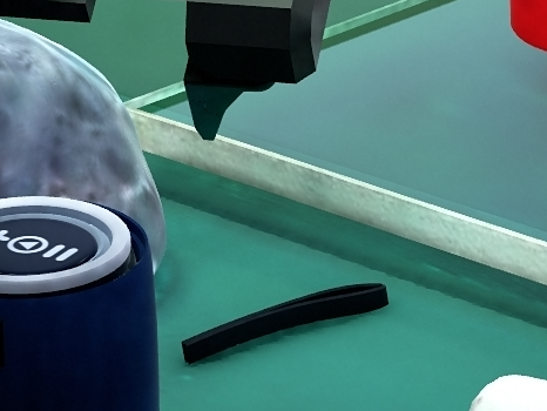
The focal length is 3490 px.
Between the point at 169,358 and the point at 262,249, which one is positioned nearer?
the point at 169,358

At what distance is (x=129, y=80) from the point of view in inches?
62.72

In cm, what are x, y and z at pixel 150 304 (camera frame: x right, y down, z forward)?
(-4.2, 3.4, 119.6)

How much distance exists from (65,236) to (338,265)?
0.225 metres

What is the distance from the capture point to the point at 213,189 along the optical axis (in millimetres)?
1475

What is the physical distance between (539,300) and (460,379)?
0.247 ft

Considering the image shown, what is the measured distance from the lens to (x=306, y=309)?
1.349 m

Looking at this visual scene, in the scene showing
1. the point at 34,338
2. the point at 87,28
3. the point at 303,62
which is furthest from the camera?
the point at 87,28

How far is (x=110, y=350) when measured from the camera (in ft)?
3.866

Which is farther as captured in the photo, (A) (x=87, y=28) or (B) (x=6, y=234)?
(A) (x=87, y=28)

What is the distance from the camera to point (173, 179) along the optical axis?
1486mm

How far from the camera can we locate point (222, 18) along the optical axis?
1086mm

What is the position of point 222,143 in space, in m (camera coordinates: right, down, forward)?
(-0.021, -0.025, 1.433)

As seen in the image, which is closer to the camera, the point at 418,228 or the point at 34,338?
the point at 34,338

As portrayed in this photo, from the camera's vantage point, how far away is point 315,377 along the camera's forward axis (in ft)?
4.319

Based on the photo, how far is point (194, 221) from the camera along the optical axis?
1.446 metres

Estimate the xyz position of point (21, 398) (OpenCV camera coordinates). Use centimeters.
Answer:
(-8.5, 6.5, 117.3)

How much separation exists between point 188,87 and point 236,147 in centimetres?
31.5

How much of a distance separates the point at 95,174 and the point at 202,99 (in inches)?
8.93

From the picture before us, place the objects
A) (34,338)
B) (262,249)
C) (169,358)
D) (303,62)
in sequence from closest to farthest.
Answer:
(303,62)
(34,338)
(169,358)
(262,249)

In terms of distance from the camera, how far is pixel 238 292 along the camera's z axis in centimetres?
138.4

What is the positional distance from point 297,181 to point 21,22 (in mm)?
295

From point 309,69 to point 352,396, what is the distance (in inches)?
9.24
